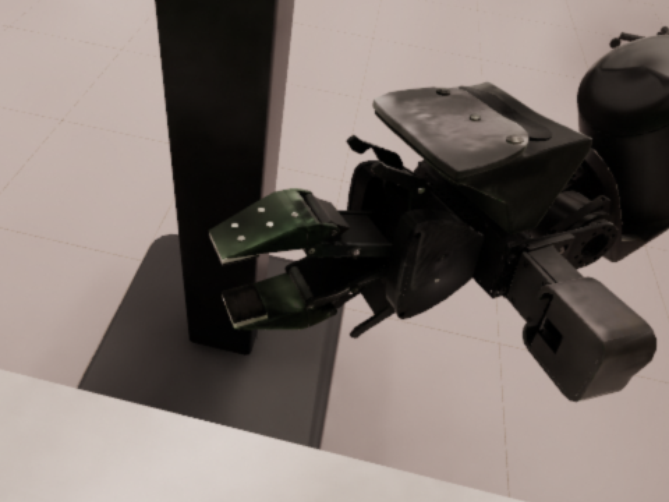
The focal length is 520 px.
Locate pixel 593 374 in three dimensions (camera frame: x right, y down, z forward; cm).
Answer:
(12.1, 5.8, 26.1)

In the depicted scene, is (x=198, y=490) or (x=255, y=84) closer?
(x=198, y=490)

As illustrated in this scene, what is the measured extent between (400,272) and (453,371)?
1428 mm

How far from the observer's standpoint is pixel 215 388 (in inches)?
47.78

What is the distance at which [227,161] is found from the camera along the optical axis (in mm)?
806

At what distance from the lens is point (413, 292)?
320 mm

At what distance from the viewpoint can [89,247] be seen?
171.4 centimetres

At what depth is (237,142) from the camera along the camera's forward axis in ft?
2.54

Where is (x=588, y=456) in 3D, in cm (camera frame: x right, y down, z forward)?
(70.5, 57.1, 155.5)

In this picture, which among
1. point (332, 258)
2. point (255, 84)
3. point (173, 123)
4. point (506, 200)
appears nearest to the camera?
point (506, 200)

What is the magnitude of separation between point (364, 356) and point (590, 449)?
0.67 meters

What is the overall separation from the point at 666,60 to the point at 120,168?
1.95 metres

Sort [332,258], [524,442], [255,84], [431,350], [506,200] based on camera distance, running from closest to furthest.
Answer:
[506,200] → [332,258] → [255,84] → [524,442] → [431,350]

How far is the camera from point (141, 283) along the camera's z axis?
1355 mm

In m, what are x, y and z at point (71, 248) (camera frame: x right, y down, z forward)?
(-0.886, -0.007, 1.698)

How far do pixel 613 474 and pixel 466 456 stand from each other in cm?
41.0

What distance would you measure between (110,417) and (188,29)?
0.48m

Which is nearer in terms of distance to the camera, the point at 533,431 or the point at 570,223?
the point at 570,223

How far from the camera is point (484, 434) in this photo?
1542 mm

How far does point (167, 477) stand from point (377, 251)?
14.95 inches

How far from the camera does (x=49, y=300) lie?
1.57 meters

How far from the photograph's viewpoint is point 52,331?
150.6 cm

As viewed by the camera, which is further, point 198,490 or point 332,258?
point 198,490
